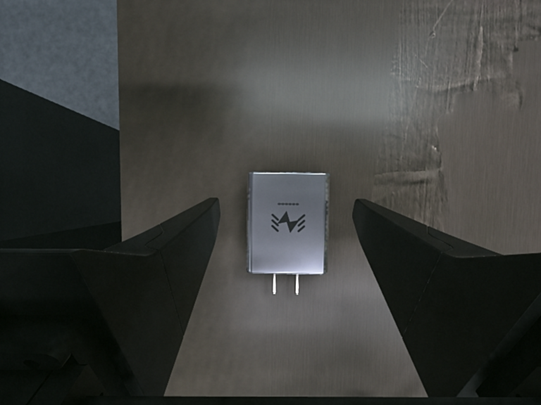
the depth at the silver charger adapter at (296, 225)?
[1] 0.116 m
[2] 0.070 m
-> [1]
the depth at point (285, 233)?
[1] 0.168 m
[2] 0.080 m
[3] 0.116 m
[4] 0.055 m
-> [3]
the depth at point (337, 220)?
[1] 0.073 m
[2] 0.143 m
[3] 0.281 m
[4] 0.037 m
-> [2]
the depth at point (177, 308)?
[1] 0.072 m
[2] 0.104 m
[3] 0.149 m
-> [1]
the depth at point (313, 48)?
[1] 0.140 m
[2] 0.056 m
[3] 0.089 m
[4] 0.036 m
-> [1]
